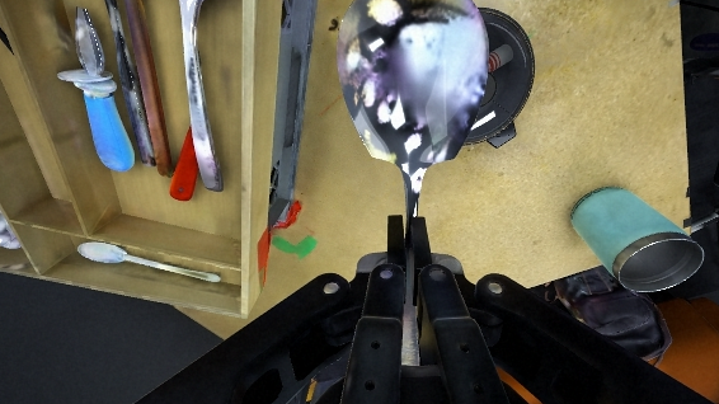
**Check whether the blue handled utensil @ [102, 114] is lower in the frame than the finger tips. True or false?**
False.

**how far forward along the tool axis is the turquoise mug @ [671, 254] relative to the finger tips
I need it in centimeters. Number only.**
16.1

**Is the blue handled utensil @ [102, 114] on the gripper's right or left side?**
left

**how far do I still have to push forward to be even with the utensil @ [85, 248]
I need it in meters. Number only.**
0.132

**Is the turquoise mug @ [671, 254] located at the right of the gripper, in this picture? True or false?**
True.

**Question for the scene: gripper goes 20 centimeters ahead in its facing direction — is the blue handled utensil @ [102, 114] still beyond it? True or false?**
False.

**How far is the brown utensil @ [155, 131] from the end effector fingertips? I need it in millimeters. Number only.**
239

